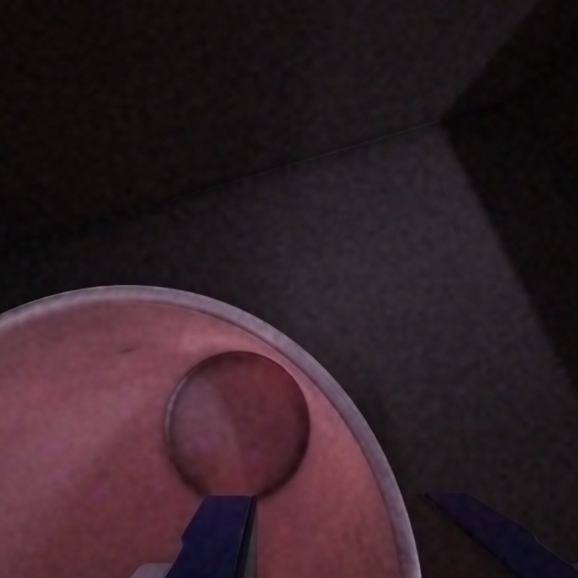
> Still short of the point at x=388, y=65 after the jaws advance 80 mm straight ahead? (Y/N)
N.
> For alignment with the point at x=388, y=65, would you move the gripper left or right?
Right.
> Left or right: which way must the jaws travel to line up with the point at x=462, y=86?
Right.
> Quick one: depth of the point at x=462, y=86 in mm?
About 139 mm.
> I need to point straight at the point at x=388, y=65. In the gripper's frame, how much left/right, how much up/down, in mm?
Right by 37 mm and up by 174 mm.
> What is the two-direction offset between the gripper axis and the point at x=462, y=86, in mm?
Right by 89 mm and up by 191 mm.
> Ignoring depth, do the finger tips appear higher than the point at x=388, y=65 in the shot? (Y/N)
N.
